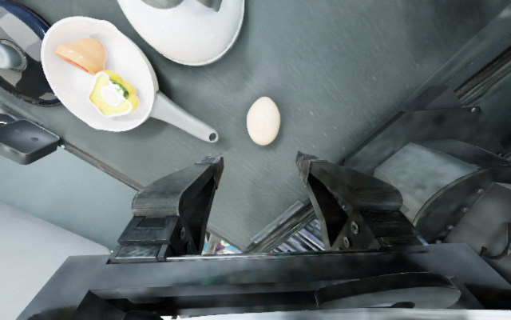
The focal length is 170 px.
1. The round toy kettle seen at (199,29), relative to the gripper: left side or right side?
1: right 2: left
2
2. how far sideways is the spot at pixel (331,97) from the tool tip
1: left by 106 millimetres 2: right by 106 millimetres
2
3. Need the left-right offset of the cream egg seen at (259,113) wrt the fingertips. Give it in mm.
right by 4 millimetres
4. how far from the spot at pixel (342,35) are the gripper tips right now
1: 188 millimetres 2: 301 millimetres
1
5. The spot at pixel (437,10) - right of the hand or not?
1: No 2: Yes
2
